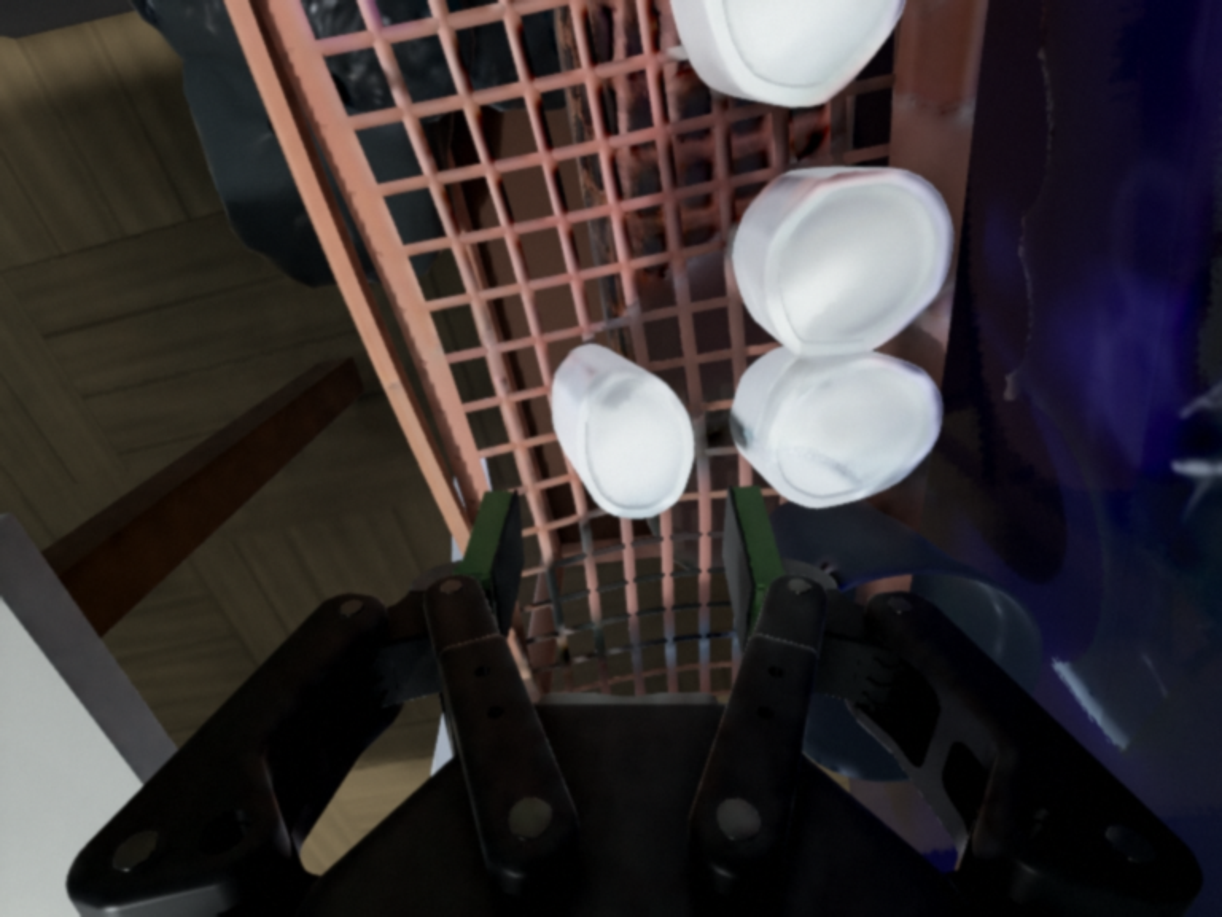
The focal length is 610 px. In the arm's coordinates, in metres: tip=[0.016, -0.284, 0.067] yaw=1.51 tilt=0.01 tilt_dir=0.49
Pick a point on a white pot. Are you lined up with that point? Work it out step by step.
White pot: at (618, 425)
Going straight down, the gripper lands at: (618, 455)
Error right in the image ≈ 0.000 m
Error up in the image ≈ 0.011 m
Image right, in the arm's axes = (cos(yaw), sin(yaw)) = (cos(1.51), sin(1.51)) = (0.061, 0.998)
Image up, in the arm's axes = (-sin(yaw), cos(yaw)) = (-0.998, 0.061)
Move = error right × image right + error up × image up = 0.000 × (0.061, 0.998) + 0.011 × (-0.998, 0.061) = (-0.011, 0.001) m
New position = tip + move = (0.016, -0.284) + (-0.011, 0.001) = (0.005, -0.283) m
Distance to move = √((-0.011)² + 0.001²) = 0.011 m
Lined up (within 0.02 m)? 0.011 < 0.02, so yes
